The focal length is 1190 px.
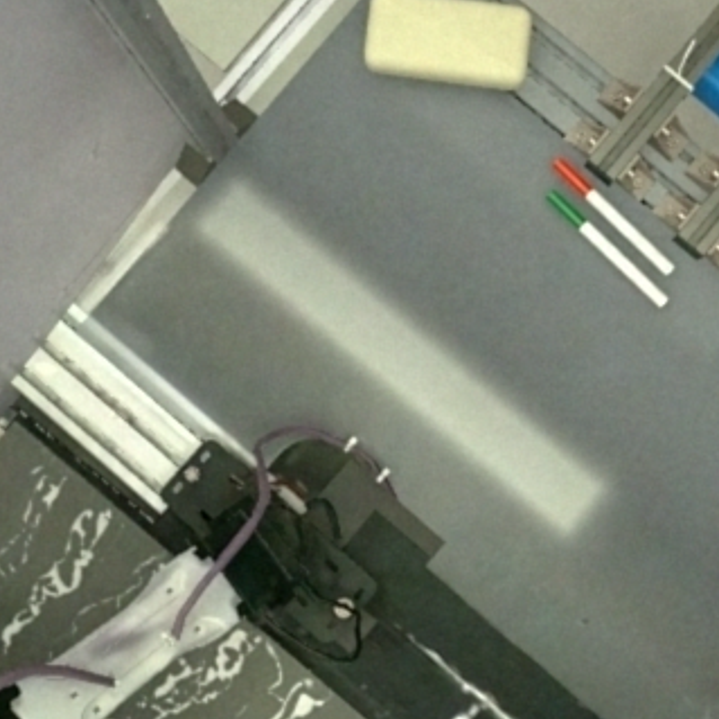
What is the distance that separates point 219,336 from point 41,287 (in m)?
0.163

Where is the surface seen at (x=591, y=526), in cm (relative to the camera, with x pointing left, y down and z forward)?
(-20.7, 14.9, 104.9)

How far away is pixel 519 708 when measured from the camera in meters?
1.042

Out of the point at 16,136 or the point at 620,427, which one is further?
the point at 620,427

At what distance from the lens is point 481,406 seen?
3.472 feet

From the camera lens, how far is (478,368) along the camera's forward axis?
3.478ft

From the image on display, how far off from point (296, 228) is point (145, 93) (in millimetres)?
199

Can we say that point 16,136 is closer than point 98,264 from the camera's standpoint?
Yes

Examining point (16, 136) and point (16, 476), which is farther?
point (16, 476)

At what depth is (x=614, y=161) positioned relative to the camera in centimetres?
105.7

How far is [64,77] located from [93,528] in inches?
16.94

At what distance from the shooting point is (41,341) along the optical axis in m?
1.073

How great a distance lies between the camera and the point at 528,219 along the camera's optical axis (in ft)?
3.497

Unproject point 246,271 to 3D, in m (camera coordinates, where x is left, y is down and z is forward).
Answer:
(0.099, -0.078, 1.073)

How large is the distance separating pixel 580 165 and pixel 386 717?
1.710 ft

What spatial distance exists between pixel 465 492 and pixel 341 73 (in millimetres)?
392

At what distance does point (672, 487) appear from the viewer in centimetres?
104.8

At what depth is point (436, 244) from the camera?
3.503ft

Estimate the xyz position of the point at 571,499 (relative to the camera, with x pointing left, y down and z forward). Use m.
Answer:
(-0.189, 0.124, 1.051)

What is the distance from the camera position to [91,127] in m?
0.873

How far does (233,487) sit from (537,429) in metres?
0.273
